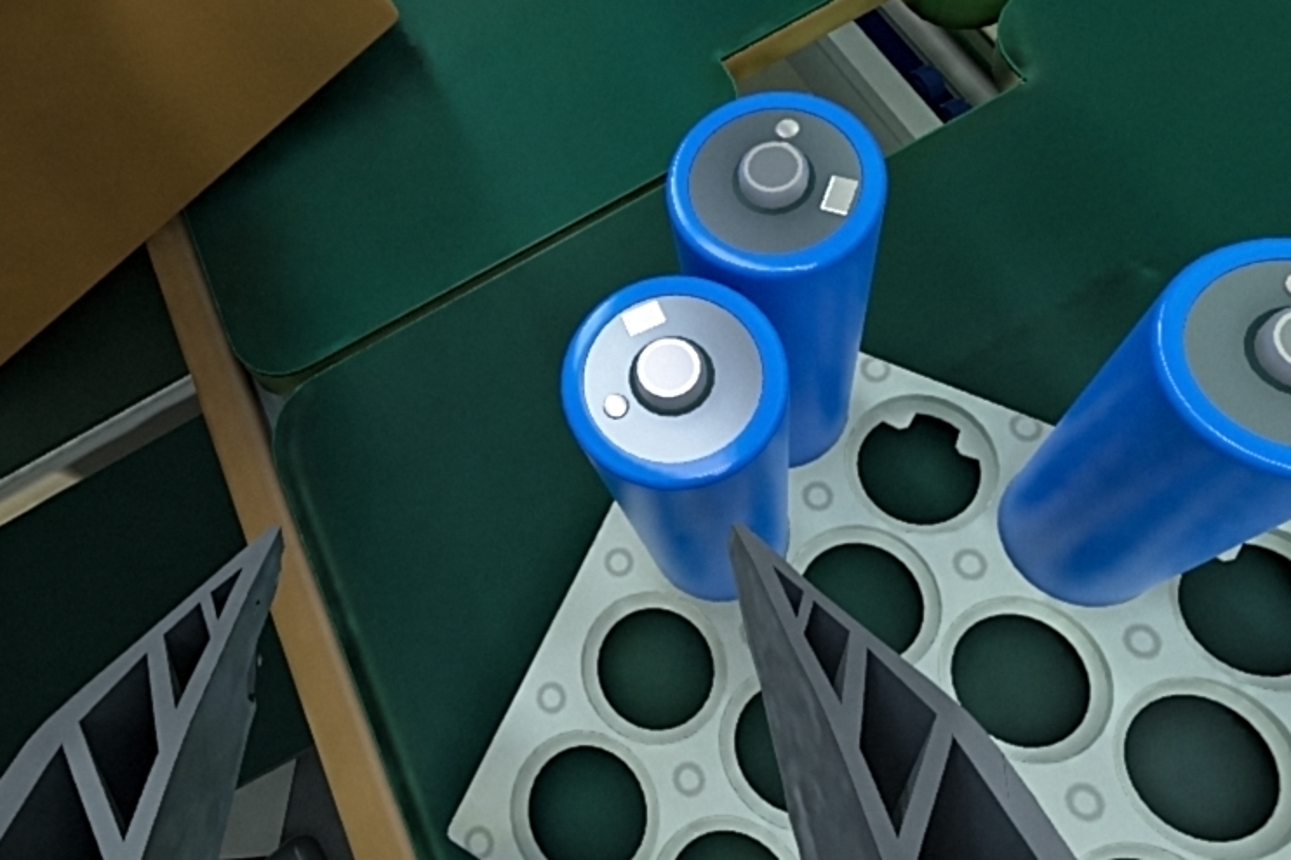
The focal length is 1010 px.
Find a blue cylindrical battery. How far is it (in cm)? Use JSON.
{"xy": [693, 455], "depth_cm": 17.2}
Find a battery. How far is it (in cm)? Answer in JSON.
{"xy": [1248, 324], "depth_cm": 15.8}
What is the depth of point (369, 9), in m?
0.362
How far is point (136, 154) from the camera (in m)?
0.367
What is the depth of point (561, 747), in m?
0.287
